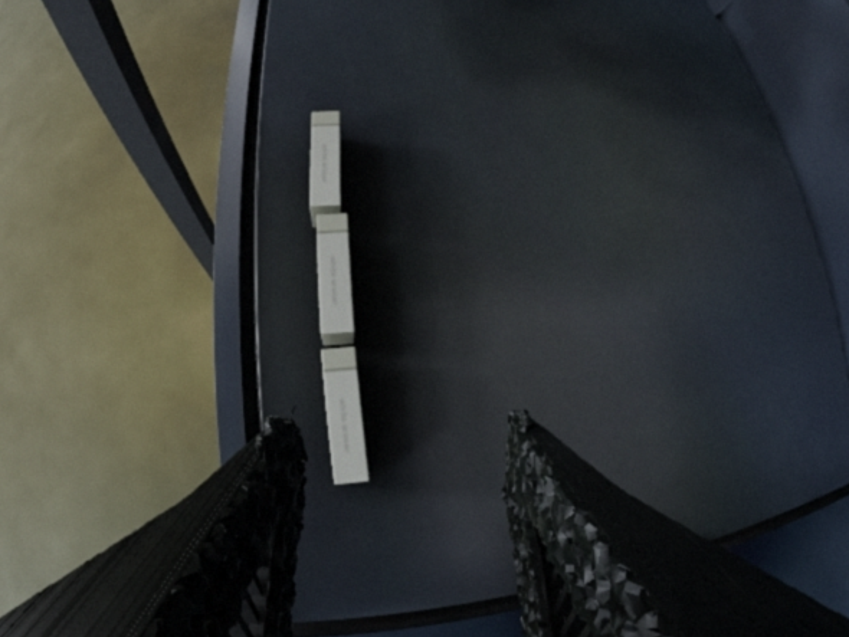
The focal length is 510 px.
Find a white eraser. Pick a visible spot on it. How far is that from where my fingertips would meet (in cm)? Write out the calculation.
Where the fingertips would meet: at (402, 441), depth ≈ 9.9 cm
White eraser: at (328, 253), depth ≈ 16.1 cm
Ahead = object depth − fingertip depth = 16.1 − 9.9 = 6.2 cm
Right of the fingertips ≈ -2.7 cm
Down from the fingertips ≈ -4.8 cm
Distance = √(ahead² + right² + down²) = √(6.2² + (-2.7)² + (-4.8)²) = 8.3 cm
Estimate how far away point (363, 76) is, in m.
0.201
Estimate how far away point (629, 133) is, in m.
0.218
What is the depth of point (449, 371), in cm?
17.6
